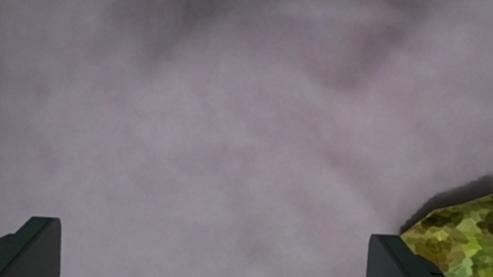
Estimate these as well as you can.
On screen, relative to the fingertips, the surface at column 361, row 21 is higher.
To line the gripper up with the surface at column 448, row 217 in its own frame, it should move 4 in to the right and 1 in down.
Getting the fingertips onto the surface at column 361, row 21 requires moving 3 in to the right, 3 in up and 4 in forward.
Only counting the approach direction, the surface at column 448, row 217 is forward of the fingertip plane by 4 in.
